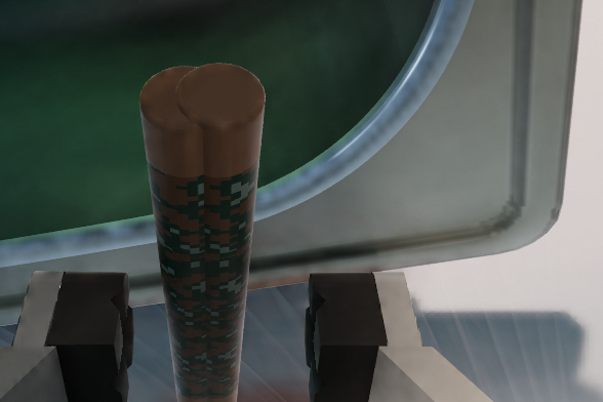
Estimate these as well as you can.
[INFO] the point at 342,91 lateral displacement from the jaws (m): right by 0.043
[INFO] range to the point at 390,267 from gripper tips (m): 0.197
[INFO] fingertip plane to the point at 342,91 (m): 0.158
